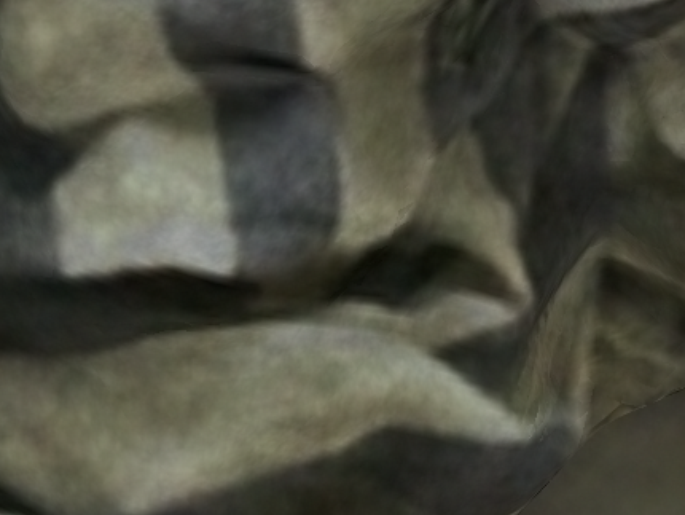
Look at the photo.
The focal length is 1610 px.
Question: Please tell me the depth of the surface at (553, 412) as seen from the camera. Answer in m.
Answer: 0.285

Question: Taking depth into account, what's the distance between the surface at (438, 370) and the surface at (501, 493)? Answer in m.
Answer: 0.024

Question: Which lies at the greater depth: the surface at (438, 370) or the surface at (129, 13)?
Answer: surface at (438, 370)

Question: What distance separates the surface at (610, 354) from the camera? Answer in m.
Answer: 0.294

